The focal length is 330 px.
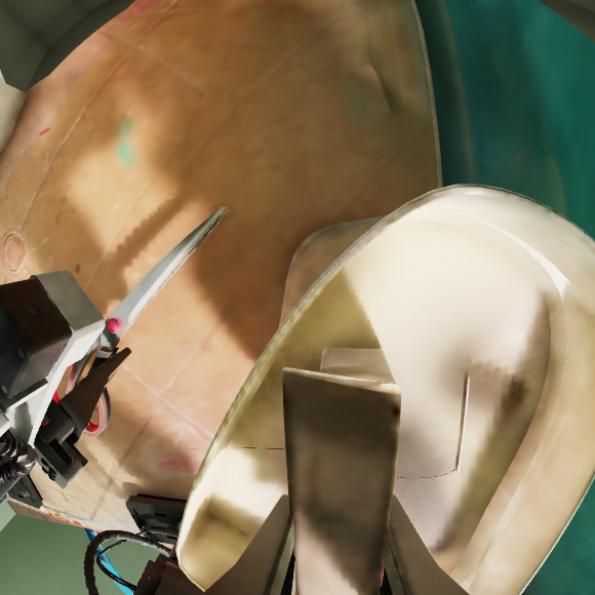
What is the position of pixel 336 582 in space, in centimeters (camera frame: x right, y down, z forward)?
(0.8, 7.7, 6.7)

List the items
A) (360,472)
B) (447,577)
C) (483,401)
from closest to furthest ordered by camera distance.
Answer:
(447,577) → (360,472) → (483,401)

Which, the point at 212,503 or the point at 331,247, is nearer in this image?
the point at 212,503

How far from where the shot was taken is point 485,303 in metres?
0.082

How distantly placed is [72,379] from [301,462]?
23.2 centimetres

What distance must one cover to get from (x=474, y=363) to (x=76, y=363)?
0.257m

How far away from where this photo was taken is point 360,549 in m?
0.065

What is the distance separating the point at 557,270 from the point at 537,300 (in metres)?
0.016

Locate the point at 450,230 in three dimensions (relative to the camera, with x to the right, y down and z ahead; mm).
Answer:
(39, -18, 79)

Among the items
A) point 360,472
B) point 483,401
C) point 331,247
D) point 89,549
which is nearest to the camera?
point 360,472

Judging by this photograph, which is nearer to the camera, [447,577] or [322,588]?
[447,577]

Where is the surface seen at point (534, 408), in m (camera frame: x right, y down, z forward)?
(0.077, 0.036, 0.085)

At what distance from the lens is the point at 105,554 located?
0.537 m

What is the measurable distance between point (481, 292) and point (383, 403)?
0.146 feet

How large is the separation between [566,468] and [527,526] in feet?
0.084

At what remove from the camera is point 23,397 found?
0.302 ft

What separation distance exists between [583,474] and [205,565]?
12.4 cm

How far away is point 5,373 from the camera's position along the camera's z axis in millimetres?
82

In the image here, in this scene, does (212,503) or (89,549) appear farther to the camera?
(89,549)

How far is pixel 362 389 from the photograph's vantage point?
0.210ft

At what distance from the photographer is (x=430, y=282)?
0.083 m

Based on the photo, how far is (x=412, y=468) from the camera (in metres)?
0.094

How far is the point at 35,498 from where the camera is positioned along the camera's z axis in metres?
0.322
